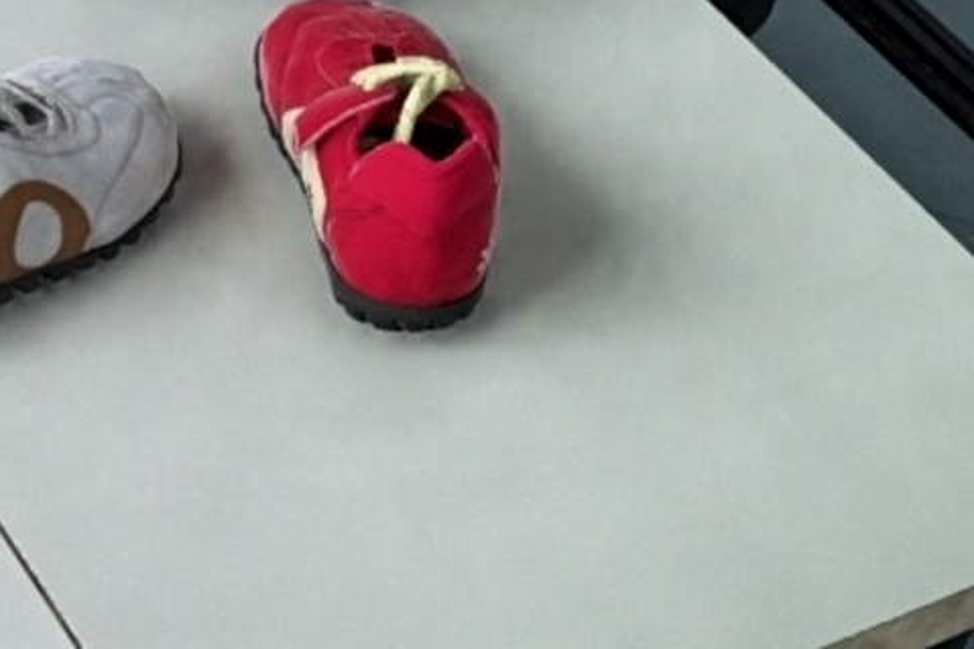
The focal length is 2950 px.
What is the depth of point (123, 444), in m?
0.940
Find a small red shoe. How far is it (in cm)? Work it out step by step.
Pixel: (377, 184)
Edge pixels: (303, 191), (497, 115)
Apparent size = √((497 - 303)² + (191 - 115)²) = 208 px
Real size ≈ 7.3 cm
Depth = focal length · real size / apparent size = 2950 · 7.3 / 208 = 103.5 cm
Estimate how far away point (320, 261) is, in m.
1.033
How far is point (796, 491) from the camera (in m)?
0.989
